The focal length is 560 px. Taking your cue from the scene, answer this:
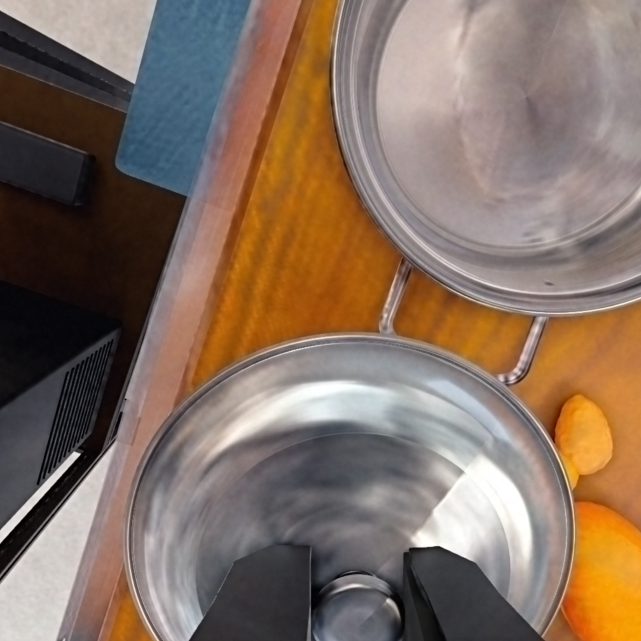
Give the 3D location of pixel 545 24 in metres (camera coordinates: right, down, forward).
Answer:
(0.055, -0.073, 0.136)

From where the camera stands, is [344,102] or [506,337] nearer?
[344,102]

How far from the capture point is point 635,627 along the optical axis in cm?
15.0

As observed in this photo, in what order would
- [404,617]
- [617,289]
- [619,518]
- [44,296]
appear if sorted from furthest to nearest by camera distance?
[44,296] > [619,518] > [617,289] > [404,617]

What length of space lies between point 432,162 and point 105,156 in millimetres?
590

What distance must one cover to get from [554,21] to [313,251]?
0.269 feet

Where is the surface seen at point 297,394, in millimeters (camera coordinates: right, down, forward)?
(-4, 14, 104)

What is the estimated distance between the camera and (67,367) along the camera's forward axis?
21.23 inches

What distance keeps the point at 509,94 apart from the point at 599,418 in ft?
0.29

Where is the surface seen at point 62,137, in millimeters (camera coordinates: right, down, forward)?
(-296, -211, 638)

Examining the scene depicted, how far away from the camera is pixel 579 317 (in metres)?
0.15

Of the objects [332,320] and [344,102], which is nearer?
[344,102]

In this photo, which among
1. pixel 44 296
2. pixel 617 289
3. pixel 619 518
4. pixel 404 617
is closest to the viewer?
pixel 404 617

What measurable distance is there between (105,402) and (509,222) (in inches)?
26.28

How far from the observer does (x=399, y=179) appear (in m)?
0.14

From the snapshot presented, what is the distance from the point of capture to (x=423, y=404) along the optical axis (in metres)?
0.10

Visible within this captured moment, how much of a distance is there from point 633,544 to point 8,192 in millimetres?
708

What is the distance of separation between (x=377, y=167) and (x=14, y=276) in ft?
2.16

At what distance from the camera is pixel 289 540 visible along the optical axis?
0.10m

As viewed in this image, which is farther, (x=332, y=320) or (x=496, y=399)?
(x=332, y=320)

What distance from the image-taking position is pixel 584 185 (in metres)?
0.14

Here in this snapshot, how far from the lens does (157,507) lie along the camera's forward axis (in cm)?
10.9

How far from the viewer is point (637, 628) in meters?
0.15
